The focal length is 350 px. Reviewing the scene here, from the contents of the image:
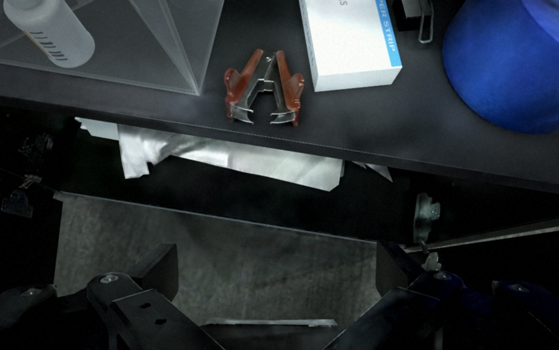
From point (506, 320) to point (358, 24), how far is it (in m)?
0.190

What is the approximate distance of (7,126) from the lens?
456 millimetres

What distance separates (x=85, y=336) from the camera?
0.099 m

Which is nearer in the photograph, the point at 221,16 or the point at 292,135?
the point at 292,135

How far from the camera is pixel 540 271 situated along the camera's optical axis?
281 mm

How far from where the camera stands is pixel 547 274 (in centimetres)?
27.2

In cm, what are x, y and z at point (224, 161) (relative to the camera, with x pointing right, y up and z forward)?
(-9.0, 2.3, 56.7)

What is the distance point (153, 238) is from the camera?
679 mm

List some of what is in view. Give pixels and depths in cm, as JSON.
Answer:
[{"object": "staple remover", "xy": [239, 92], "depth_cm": 20.6}, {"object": "binder clip", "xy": [416, 17], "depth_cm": 23.7}]

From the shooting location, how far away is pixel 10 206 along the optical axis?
18.42 inches

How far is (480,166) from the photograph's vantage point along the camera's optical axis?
0.224 meters

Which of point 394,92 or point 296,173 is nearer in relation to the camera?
point 394,92

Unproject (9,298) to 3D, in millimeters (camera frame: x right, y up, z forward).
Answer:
(-72, -33, 93)

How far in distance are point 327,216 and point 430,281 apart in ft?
1.550

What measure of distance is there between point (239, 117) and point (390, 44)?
0.108 meters

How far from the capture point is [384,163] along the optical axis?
9.30 inches

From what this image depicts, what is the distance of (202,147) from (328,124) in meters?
0.367

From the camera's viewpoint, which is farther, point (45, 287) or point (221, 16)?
point (221, 16)
